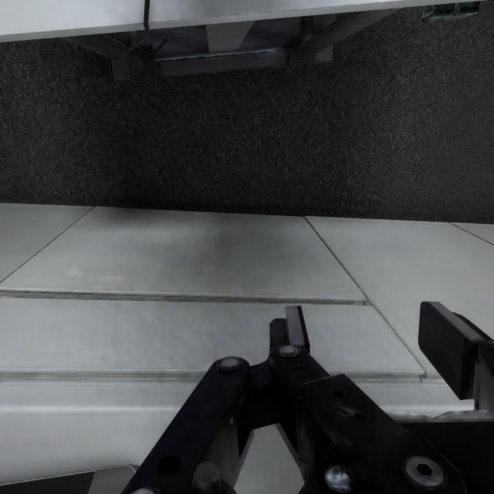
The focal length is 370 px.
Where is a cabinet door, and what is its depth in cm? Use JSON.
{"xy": [299, 270], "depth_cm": 72.1}
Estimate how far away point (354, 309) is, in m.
0.585
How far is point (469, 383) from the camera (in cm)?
12.3
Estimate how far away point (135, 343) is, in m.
0.465
